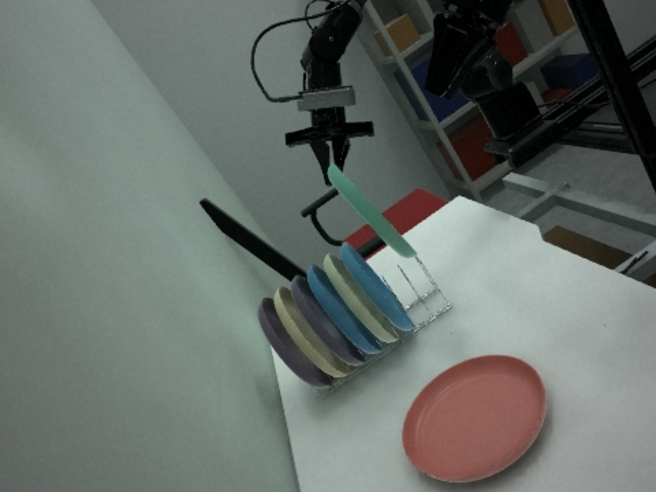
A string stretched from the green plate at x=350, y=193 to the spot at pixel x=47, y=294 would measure 411 millimeters.
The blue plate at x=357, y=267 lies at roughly 883 millimeters from the camera.
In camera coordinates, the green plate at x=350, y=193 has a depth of 767 millimeters.
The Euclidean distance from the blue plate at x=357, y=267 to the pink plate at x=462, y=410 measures 281 millimeters.
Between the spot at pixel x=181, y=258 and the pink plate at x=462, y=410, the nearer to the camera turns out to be the pink plate at x=462, y=410.
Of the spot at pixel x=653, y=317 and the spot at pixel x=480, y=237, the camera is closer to the spot at pixel x=653, y=317.
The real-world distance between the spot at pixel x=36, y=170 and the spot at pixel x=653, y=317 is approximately 800 millimeters.
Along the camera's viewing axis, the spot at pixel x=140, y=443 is 487 millimeters out.
